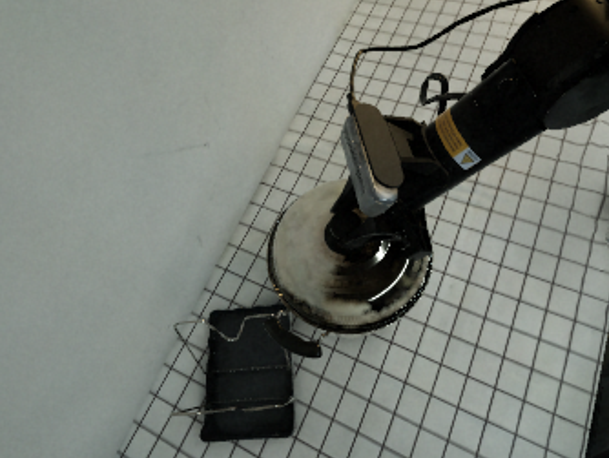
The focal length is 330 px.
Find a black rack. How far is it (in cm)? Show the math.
Location: (243, 347)
Edge pixels: (227, 310), (235, 441)
Span in the image = √((235 − 227)² + (441 − 310)²) = 131 px
Real span ≈ 20.2 cm
Distance from the camera = focal length × real span ÷ span in the image = 330 × 20.2 ÷ 131 = 50.9 cm
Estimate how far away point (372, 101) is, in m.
0.701
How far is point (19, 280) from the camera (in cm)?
29.3
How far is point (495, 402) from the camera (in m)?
0.471
